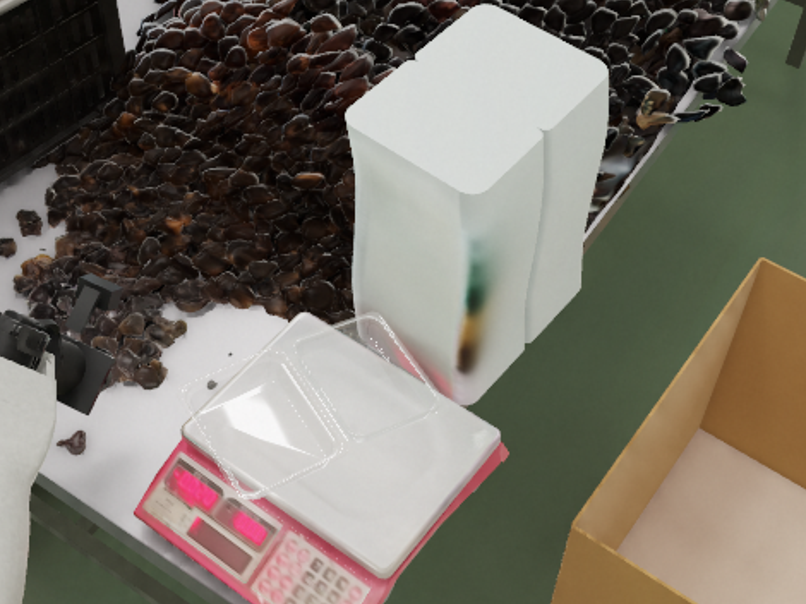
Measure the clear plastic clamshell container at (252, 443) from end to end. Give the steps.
True size ≈ 26.6 cm
Endpoints: (206, 447), (410, 355)
Size in pixels = √((410 − 206)² + (447 − 355)²) = 224 px
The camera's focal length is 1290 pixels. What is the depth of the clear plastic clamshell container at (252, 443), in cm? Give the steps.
Depth = focal length × true size ÷ size in pixels = 1290 × 26.6 ÷ 224 = 153.2 cm
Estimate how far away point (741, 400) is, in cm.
244.4
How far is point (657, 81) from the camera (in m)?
2.033
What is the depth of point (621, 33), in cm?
201.0
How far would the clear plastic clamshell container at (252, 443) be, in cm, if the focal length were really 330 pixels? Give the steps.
Depth = focal length × true size ÷ size in pixels = 330 × 26.6 ÷ 224 = 39.2 cm
